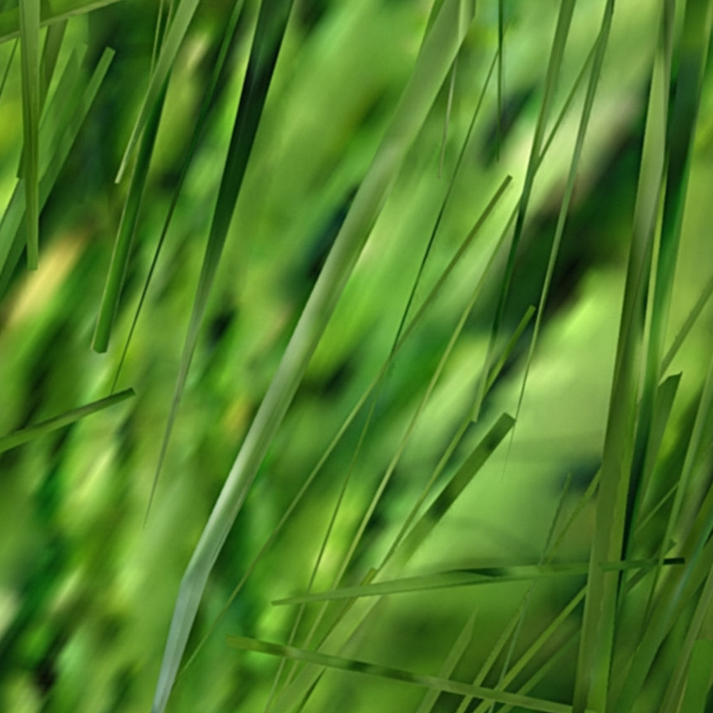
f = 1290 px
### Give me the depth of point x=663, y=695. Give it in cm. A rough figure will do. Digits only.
33

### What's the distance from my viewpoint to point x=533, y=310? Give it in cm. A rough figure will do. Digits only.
30

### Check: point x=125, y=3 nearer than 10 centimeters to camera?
no

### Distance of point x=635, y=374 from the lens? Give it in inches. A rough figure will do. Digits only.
11

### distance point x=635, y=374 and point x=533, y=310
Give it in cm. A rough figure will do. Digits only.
3

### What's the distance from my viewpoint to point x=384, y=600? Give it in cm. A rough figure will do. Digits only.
34

